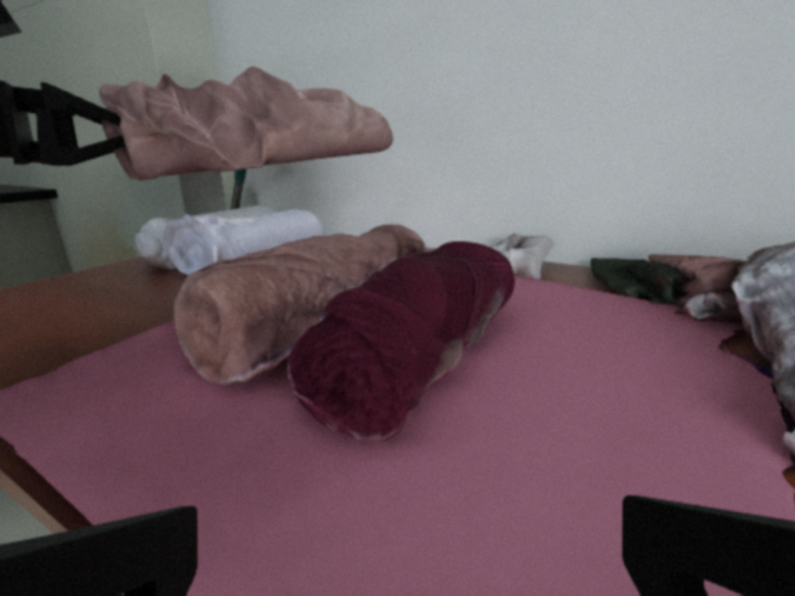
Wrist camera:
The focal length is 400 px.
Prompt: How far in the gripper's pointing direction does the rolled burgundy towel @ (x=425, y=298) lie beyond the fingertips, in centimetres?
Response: 28.7 centimetres forward.

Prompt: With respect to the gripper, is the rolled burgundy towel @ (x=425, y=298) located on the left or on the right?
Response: Looks like right.

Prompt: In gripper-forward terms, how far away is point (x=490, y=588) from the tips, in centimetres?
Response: 12.2 centimetres in the pointing direction.

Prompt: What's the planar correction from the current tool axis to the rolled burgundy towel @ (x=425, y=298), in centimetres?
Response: It's 2.5 centimetres right and 4.3 centimetres up in the gripper's frame.

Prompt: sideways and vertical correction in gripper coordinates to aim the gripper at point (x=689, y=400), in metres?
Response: Aligning the claw with point (x=689, y=400) in the gripper frame takes 0.260 metres right and 0.048 metres down.

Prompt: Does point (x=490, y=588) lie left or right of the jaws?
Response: Pretty sure it's right.

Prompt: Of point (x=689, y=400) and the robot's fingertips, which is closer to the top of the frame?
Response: Point (x=689, y=400) is closer to the top edge than the robot's fingertips.

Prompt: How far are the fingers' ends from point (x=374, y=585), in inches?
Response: 6.4 inches away.

